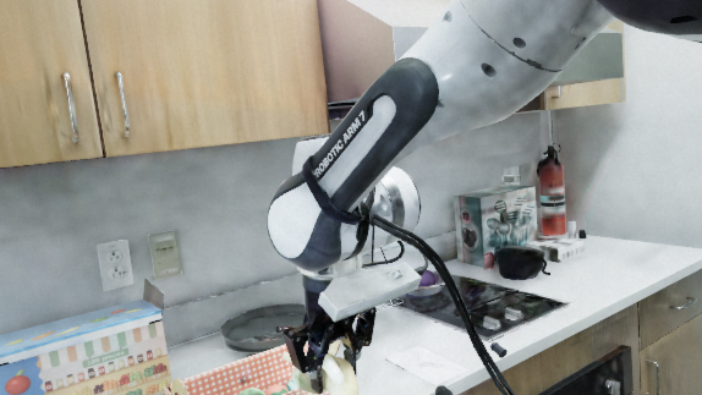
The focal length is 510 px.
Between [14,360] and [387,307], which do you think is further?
[387,307]

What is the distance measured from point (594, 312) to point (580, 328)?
2.62 inches

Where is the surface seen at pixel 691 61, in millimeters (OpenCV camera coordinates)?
(1105, -440, 1625)

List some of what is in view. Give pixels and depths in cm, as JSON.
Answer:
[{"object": "cupboard door", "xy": [690, 347], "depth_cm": 156.2}, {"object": "cardboard box", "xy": [508, 206], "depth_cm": 170.8}, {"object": "white carton", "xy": [559, 253], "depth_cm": 164.9}, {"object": "fire extinguisher", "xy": [548, 168], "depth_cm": 197.9}, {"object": "black container", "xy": [531, 263], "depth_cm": 149.7}]

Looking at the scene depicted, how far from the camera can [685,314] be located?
1529 mm

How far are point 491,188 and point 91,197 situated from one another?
4.147 feet

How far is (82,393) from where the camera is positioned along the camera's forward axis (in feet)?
3.149

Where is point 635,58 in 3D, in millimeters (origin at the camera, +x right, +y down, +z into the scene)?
(1002, -491, 1770)

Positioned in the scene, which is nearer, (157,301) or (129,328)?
(129,328)

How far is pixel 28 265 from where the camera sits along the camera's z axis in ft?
3.744

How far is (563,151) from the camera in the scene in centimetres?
206.7

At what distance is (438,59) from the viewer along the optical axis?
40.7cm

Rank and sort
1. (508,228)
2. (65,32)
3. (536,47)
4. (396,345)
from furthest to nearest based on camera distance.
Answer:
(508,228)
(396,345)
(65,32)
(536,47)

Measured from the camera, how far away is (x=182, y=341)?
52.02 inches

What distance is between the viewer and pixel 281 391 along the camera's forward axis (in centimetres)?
91.2

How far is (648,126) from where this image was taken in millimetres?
1769

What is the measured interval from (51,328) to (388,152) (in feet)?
3.022

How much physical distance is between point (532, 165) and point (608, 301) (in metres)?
0.885
